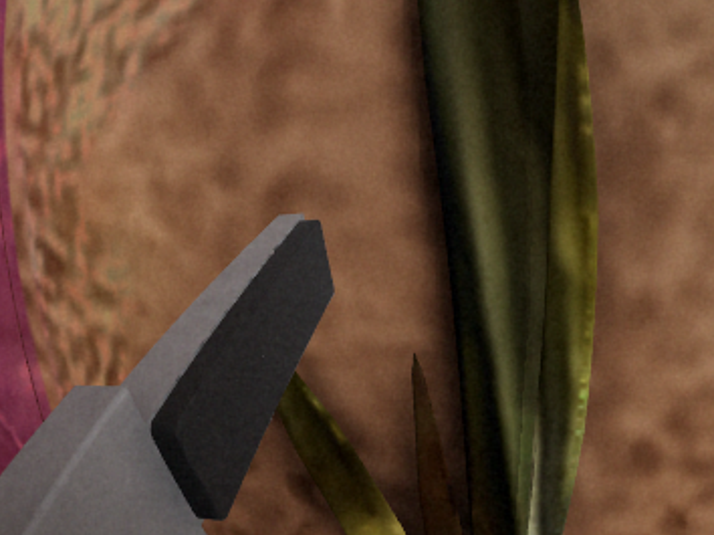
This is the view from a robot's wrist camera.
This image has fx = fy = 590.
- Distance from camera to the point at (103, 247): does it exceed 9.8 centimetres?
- yep
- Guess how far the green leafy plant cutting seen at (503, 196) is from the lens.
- 13.3 centimetres
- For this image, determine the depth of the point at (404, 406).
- 15.6 centimetres
